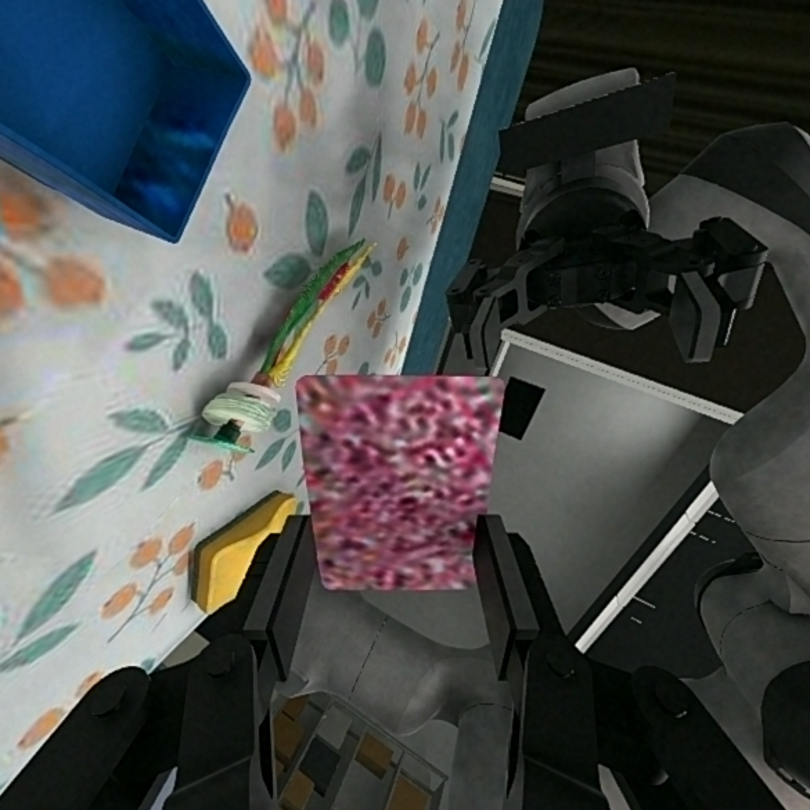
[INFO] hand lateral shift for the feather toy seen at [255, 413] (cm; positive means right): -9
[INFO] sensor-to-feather toy seen at [255, 413] distance (cm): 22
